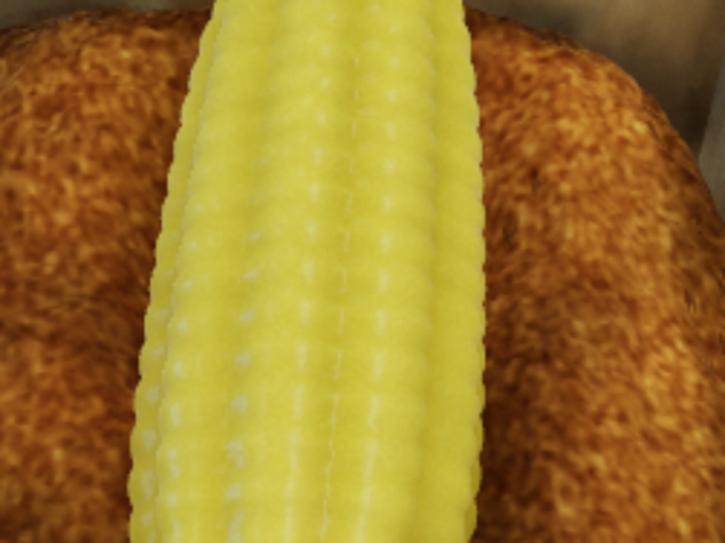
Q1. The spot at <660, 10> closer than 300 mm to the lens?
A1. yes

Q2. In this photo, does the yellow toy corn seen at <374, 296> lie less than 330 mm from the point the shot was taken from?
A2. yes

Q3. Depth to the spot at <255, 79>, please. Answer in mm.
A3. 169

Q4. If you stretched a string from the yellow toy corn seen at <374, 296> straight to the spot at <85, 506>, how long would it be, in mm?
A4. 39

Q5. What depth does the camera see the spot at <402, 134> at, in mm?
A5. 164

